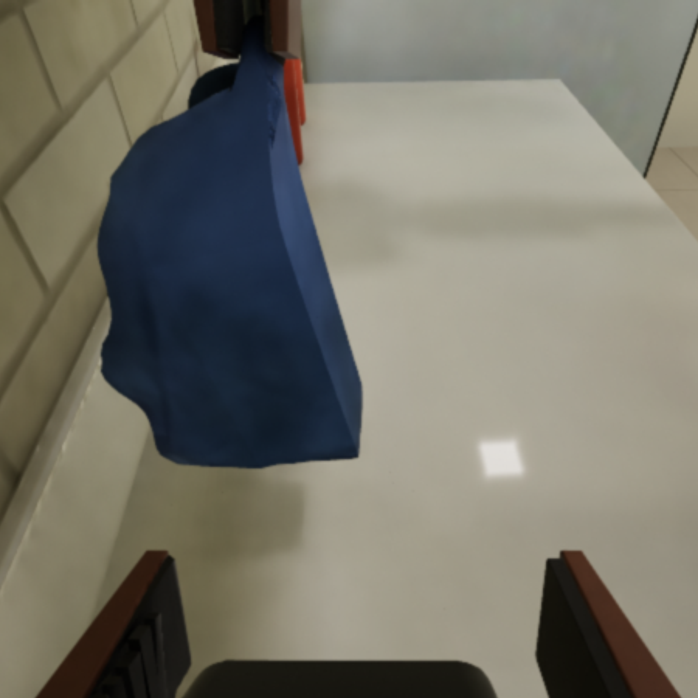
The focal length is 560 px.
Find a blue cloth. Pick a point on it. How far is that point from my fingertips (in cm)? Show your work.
Where the fingertips would meet: pixel (364, 607), depth ≈ 11.5 cm
Blue cloth: pixel (245, 394), depth ≈ 26.3 cm
Ahead = object depth - fingertip depth = 26.3 - 11.5 = 14.8 cm
Right of the fingertips ≈ -5.9 cm
Down from the fingertips ≈ -3.8 cm
Distance = sqrt(ahead^2 + right^2 + down^2) = sqrt(14.8^2 + (-5.9)^2 + (-3.8)^2) = 16.4 cm
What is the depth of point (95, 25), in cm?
43.6
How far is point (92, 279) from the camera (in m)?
0.412
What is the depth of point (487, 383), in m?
0.505
